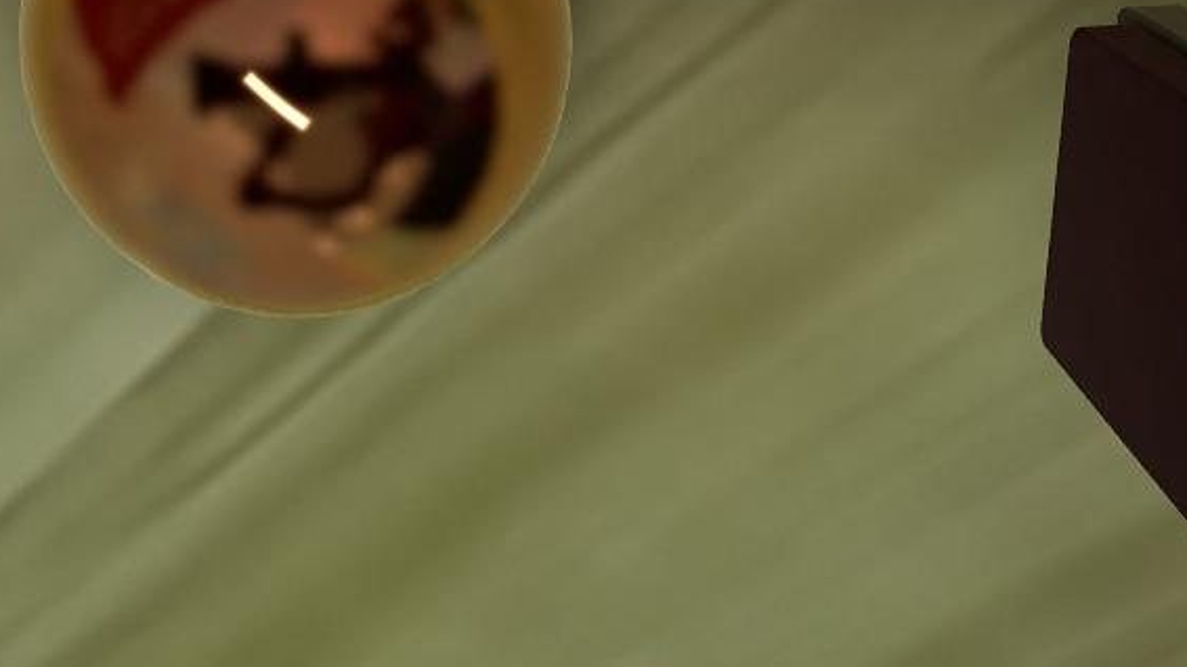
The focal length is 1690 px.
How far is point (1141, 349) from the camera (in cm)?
8.5
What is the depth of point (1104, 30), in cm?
9.2
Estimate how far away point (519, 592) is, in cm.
22.2
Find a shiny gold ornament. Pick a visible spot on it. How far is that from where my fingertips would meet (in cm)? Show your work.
Where the fingertips would meet: at (443, 211), depth ~ 9.9 cm
Shiny gold ornament: at (277, 28), depth ~ 12.4 cm
Forward = object depth - fingertip depth = 12.4 - 9.9 = 2.5 cm
Right of the fingertips ~ -1.2 cm
Down from the fingertips ~ -1.5 cm
Distance = sqrt(forward**2 + right**2 + down**2) = sqrt(2.5**2 + (-1.2)**2 + (-1.5)**2) = 3.2 cm
